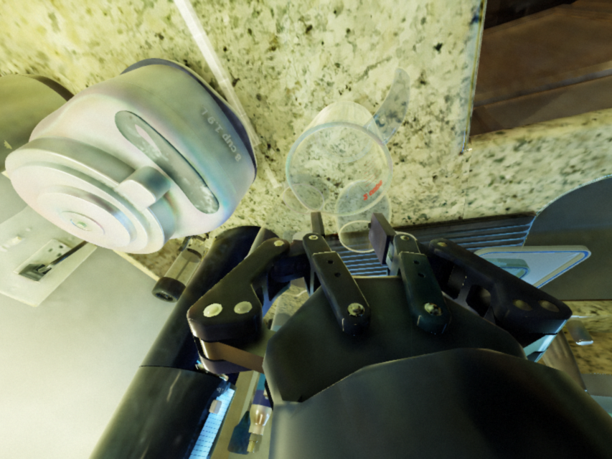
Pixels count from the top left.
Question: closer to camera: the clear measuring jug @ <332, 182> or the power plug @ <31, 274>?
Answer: clear measuring jug

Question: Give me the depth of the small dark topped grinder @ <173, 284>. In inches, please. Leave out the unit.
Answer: 20.6

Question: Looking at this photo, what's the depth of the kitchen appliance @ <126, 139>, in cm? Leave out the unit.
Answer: 25.6

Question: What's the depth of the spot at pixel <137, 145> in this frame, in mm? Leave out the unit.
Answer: 258

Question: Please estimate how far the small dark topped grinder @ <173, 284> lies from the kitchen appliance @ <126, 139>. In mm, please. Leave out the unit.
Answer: 356

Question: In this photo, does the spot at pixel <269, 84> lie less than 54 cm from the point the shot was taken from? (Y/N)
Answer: Y

